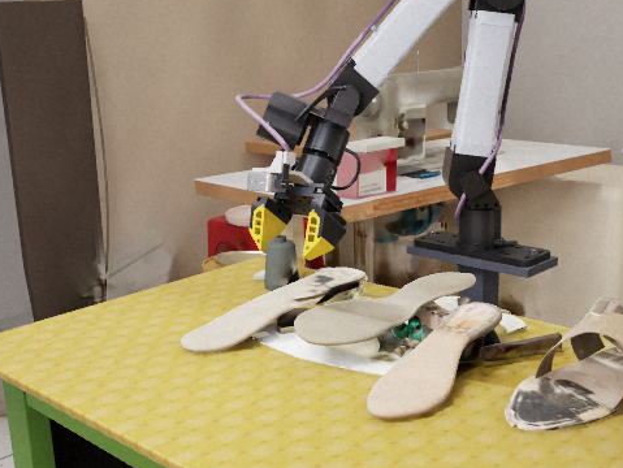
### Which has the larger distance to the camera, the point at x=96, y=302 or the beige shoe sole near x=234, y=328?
The point at x=96, y=302.

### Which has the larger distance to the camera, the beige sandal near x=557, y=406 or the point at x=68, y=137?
The point at x=68, y=137.

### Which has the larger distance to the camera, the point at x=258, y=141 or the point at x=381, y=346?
The point at x=258, y=141.

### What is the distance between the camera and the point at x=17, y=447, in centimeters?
Approx. 104.5 centimetres.

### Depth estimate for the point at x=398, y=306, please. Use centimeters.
Approx. 96.5 centimetres.

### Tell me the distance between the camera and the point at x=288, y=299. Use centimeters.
Approx. 99.6 centimetres.

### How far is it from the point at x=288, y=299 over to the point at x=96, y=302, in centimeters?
Approx. 178.9 centimetres.

